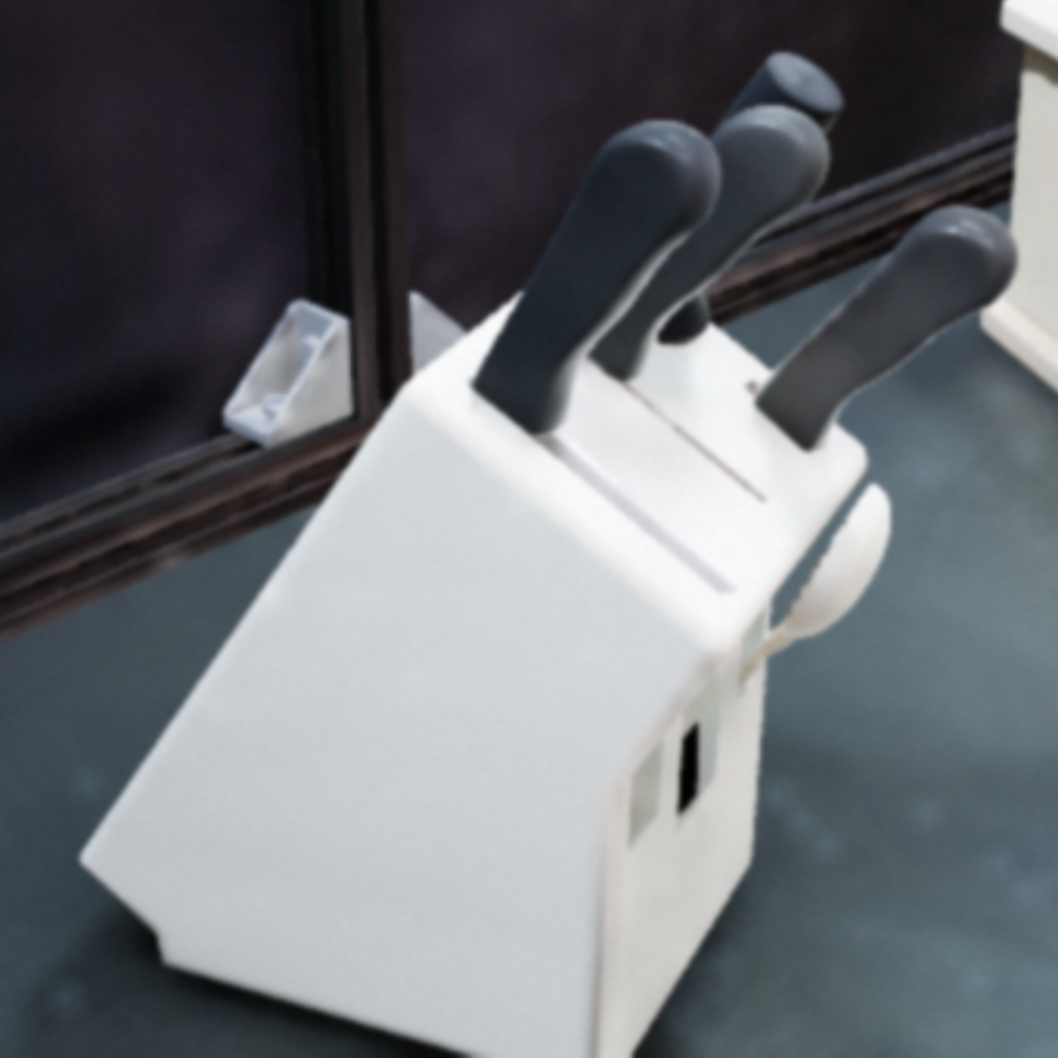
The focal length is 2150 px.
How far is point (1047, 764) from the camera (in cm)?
47.7
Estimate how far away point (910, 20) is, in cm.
76.8
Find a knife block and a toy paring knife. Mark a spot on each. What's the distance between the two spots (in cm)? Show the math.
Knife block: at (504, 696), depth ≈ 34.6 cm
Toy paring knife: at (972, 262), depth ≈ 34.9 cm
Gap across the image ≈ 10.3 cm
Depth gap = 34.9 - 34.6 = 0.3 cm
Straight-line distance = sqrt(gap across the image^2 + depth gap^2) = sqrt(10.3^2 + 0.3^2) = 10.3 cm
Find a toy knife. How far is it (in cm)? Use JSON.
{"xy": [659, 203], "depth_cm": 31.2}
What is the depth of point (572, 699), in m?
0.342
